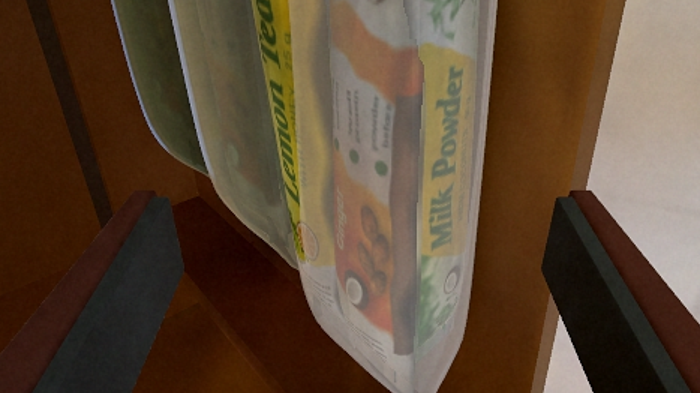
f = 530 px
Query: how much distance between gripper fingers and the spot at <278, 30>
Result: 8.1 centimetres.
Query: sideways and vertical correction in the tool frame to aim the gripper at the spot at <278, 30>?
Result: Left: 2.8 centimetres, up: 1.8 centimetres.
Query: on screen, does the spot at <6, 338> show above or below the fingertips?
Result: Below.
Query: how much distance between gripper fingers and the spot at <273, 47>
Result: 8.3 centimetres.
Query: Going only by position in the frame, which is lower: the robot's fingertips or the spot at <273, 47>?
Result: The robot's fingertips.
